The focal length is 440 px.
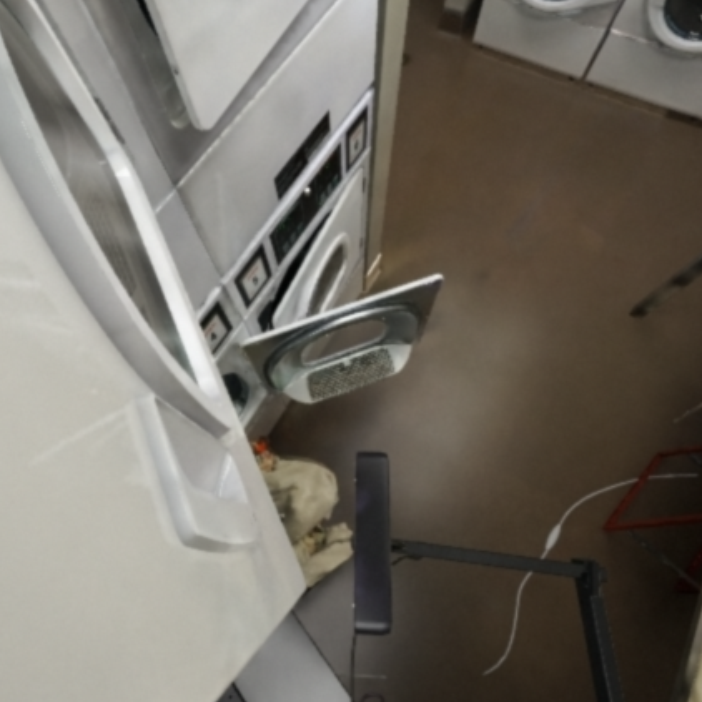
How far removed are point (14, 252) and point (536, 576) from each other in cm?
202.8

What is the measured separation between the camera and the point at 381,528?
0.426 metres

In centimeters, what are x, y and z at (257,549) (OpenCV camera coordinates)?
(-6.0, 12.8, 26.3)

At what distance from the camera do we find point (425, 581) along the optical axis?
170.5cm

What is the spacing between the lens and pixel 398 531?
5.829ft

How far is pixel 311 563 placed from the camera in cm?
149.7

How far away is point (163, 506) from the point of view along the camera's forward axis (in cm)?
15.1

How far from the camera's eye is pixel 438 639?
1.627m

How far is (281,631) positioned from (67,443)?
77.5 cm

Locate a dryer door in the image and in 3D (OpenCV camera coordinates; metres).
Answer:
(401, 308), at (0.140, -0.110, 1.269)

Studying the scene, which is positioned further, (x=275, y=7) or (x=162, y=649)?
(x=275, y=7)

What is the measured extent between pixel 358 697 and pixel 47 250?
1.933 meters

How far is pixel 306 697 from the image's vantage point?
0.685 meters

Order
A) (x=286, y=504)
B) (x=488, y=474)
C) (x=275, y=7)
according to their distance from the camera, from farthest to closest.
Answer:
(x=488, y=474), (x=286, y=504), (x=275, y=7)

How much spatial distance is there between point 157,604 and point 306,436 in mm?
1847

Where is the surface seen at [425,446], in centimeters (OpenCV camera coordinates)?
(31.8, 43.8, 191.7)

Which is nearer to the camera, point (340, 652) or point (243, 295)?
point (243, 295)

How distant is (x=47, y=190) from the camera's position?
161 mm
